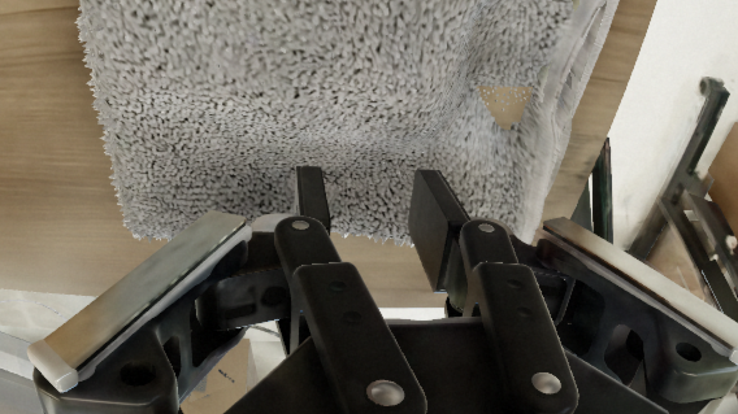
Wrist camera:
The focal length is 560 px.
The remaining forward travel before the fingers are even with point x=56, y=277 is 3.1 in.
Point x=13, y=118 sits 5.7 in from the gripper's fingertips.
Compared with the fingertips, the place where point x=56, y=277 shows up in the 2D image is lower.
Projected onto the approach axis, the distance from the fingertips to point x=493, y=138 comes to 1.5 in.
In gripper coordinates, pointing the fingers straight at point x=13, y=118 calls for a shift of 5.3 in left and 0.5 in up.
